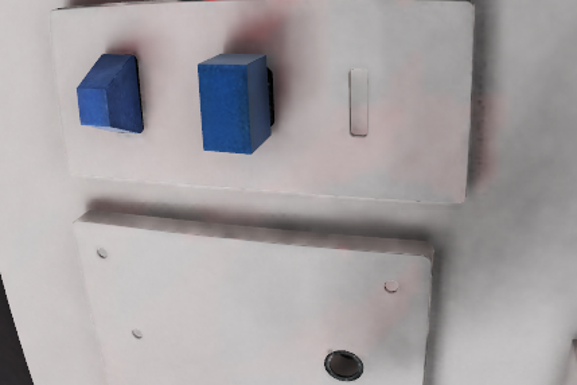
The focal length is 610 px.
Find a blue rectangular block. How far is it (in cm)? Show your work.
Position in the image: (234, 107)
Endpoints: (231, 54), (237, 153)
Size in pixels = sqrt((237 - 231)**2 + (153 - 54)**2) = 99 px
Physical size ~ 2.4 cm
Distance = focal length * physical size / size in pixels = 610 * 2.4 / 99 = 14.8 cm
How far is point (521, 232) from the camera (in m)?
0.157
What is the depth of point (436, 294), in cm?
16.8
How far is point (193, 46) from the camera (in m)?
0.151
